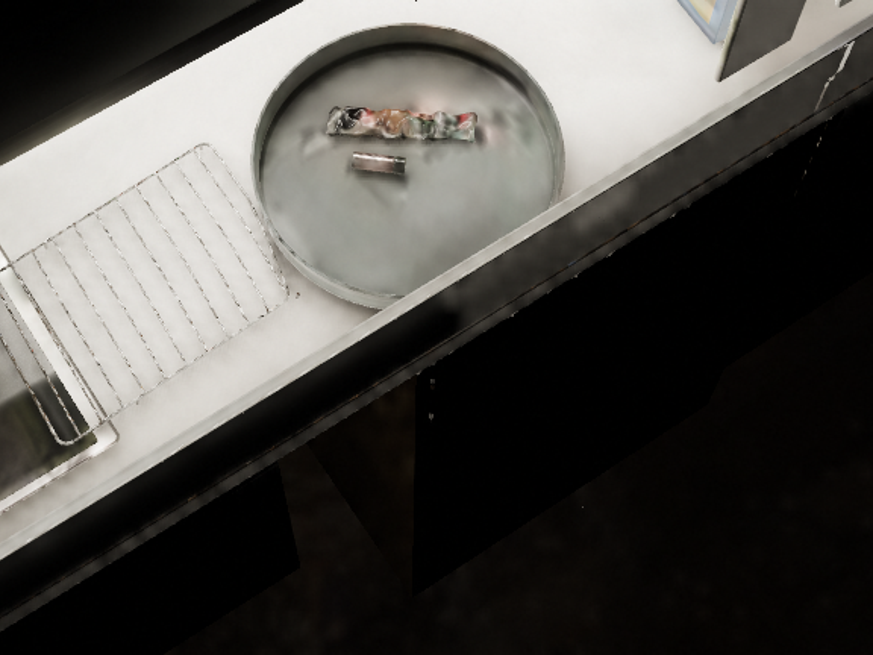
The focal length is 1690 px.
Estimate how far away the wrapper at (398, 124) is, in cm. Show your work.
Real size ≈ 12.4 cm
Edges: (327, 121), (474, 128)
Apparent size = √((474 − 327)² + (128 − 121)²) = 147 px
Depth = focal length × real size ÷ apparent size = 1690 × 12.4 ÷ 147 = 142.6 cm
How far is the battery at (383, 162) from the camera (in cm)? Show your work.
Real size ≈ 4.5 cm
Edges: (351, 159), (406, 165)
Apparent size = √((406 − 351)² + (165 − 159)²) = 55 px
Depth = focal length × real size ÷ apparent size = 1690 × 4.5 ÷ 55 = 138.3 cm
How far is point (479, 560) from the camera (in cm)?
218.4
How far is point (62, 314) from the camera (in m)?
1.367
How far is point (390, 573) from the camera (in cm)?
217.8
